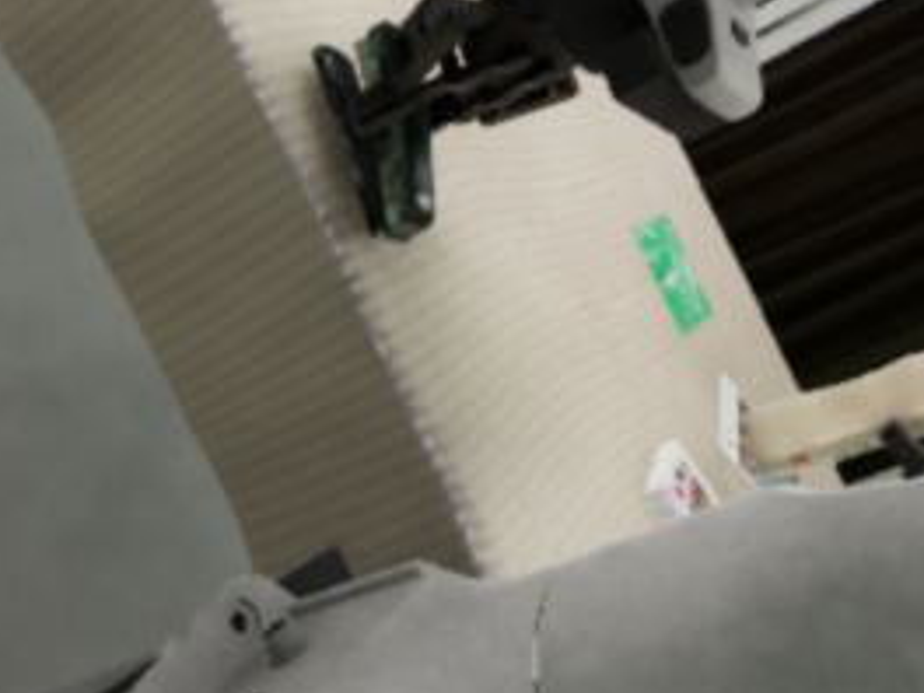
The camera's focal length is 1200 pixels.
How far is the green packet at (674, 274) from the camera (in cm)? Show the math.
Real size ≈ 9.7 cm
Edge pixels: (648, 221), (698, 324)
Size in pixels = √((698 - 648)² + (324 - 221)²) = 114 px
Depth = focal length × real size / size in pixels = 1200 × 9.7 / 114 = 102.1 cm
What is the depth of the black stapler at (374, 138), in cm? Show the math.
Real size ≈ 4.9 cm
Edge pixels: (343, 149), (429, 120)
Size in pixels = √((429 - 343)² + (149 - 120)²) = 91 px
Depth = focal length × real size / size in pixels = 1200 × 4.9 / 91 = 64.6 cm
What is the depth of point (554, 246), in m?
0.853
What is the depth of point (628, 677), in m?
0.353
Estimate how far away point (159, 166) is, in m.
0.674
